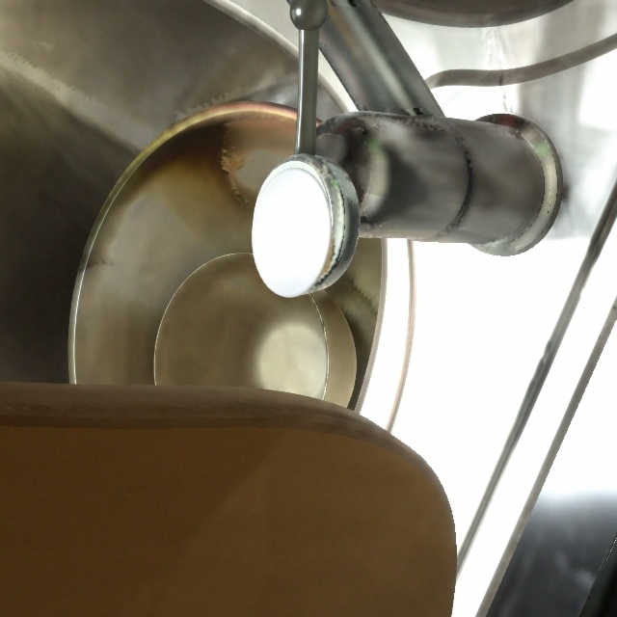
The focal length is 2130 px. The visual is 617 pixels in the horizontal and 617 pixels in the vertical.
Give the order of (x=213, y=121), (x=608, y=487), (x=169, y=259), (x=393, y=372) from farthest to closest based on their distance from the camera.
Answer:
(x=169, y=259)
(x=213, y=121)
(x=393, y=372)
(x=608, y=487)

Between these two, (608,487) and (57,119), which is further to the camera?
(57,119)

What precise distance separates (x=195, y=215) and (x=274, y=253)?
366 mm

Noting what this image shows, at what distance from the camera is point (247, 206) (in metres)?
0.970

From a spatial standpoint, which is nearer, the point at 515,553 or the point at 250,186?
the point at 515,553

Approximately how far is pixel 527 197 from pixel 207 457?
0.236m

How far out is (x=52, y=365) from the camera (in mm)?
1013

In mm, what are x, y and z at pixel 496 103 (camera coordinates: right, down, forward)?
(61, -66, 691)

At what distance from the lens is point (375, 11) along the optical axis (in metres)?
0.653

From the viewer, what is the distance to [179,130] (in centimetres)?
92.9

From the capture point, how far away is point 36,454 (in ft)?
1.377

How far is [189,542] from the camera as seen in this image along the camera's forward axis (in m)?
0.465

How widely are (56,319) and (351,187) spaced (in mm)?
434

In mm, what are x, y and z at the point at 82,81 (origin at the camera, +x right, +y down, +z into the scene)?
(-101, -101, 952)

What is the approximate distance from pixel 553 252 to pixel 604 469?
0.235 feet

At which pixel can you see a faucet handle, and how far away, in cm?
(297, 216), 59.8 cm

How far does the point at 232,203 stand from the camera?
96.9 cm

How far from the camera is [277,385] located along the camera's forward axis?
973 millimetres
